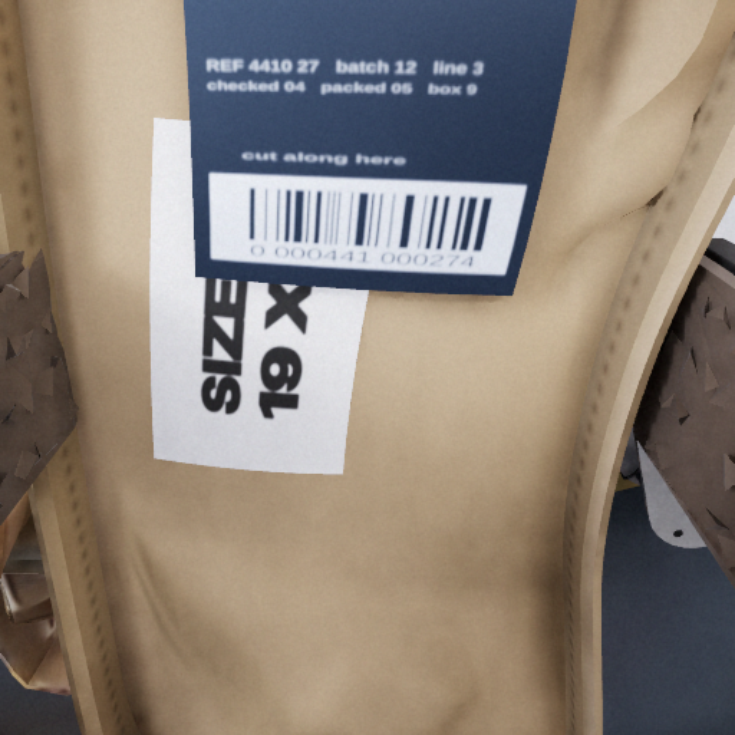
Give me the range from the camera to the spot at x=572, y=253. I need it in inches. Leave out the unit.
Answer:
3.0
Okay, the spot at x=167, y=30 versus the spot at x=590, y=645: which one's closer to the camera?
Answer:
spot at x=167, y=30
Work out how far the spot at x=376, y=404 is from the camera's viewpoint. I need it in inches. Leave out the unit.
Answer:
3.1
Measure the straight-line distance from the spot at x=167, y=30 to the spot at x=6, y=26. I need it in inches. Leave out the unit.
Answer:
0.6
